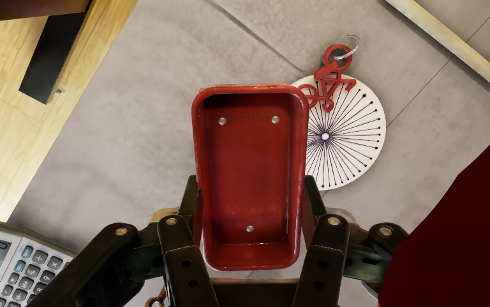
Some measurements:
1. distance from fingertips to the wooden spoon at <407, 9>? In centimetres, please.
approx. 18.8 centimeters
